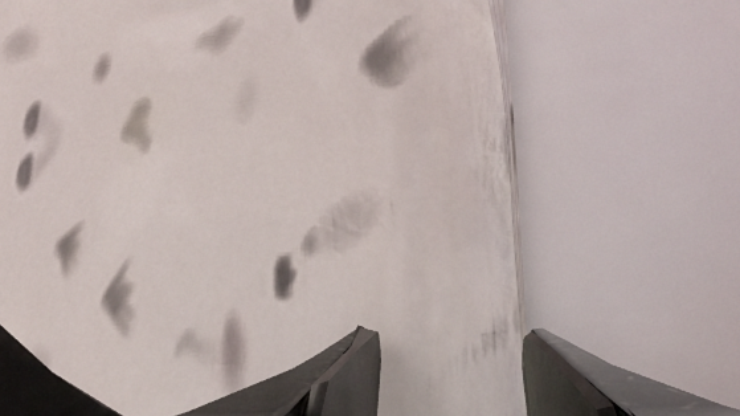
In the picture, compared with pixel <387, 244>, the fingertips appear lower.
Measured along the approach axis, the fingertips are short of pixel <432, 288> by 1.6 centimetres.
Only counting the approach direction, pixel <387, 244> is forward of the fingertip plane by 2.6 centimetres.
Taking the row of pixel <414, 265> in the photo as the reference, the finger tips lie below it.
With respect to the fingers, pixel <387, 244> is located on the left.
